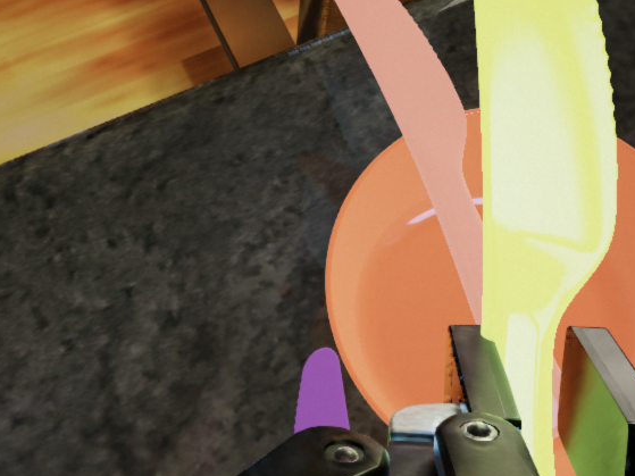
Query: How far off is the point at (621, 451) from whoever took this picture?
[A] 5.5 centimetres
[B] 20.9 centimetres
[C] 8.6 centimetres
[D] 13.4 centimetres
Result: D
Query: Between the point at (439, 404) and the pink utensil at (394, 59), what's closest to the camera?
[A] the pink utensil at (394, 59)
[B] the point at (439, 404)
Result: B
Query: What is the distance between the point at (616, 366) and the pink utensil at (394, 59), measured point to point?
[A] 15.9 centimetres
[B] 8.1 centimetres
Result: A
